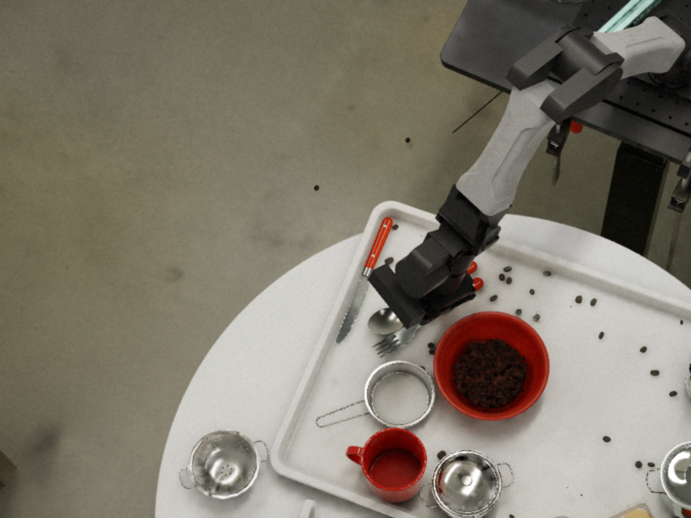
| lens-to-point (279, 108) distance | 3.60 m |
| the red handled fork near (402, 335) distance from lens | 2.62 m |
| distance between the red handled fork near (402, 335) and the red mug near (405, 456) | 0.18 m |
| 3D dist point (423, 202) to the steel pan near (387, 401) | 0.97 m |
